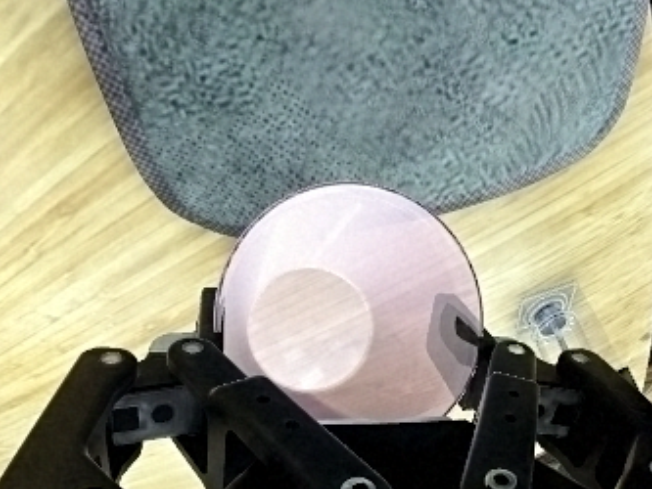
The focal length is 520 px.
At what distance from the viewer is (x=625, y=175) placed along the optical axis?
25.6 cm

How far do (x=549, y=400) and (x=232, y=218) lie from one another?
0.15 m

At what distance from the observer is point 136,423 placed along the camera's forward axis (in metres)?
0.11

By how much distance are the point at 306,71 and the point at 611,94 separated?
0.459 ft

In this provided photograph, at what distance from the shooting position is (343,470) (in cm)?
7.6

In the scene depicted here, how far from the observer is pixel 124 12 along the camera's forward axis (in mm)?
150

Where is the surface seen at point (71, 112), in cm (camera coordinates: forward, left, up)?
(17.3, 9.3, 5.1)

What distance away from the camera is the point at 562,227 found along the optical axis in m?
0.27

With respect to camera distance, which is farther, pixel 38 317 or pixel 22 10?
pixel 38 317

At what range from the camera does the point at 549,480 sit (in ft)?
0.28

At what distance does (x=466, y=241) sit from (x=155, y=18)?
0.18 metres

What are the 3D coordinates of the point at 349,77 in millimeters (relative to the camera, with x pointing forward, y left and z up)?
(185, -10, 61)

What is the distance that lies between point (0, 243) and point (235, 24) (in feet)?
0.49

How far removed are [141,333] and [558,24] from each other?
25.4 cm

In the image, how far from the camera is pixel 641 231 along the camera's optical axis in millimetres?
293

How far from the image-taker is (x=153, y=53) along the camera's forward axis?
0.16 metres

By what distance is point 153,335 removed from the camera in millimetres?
271

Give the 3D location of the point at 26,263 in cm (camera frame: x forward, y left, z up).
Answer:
(21.8, 14.2, -0.9)

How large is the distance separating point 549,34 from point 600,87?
39 mm
